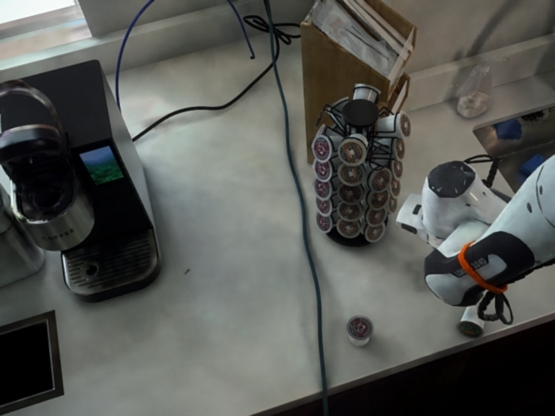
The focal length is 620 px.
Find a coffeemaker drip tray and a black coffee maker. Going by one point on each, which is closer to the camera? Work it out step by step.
Coffeemaker drip tray: at (114, 270), depth ≈ 129.9 cm
Black coffee maker: at (74, 107), depth ≈ 117.4 cm
Compare the depths: 117.4 < 129.9
Closer to the camera: black coffee maker
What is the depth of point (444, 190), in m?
0.93
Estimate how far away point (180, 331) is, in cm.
125.1
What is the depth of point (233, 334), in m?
1.24
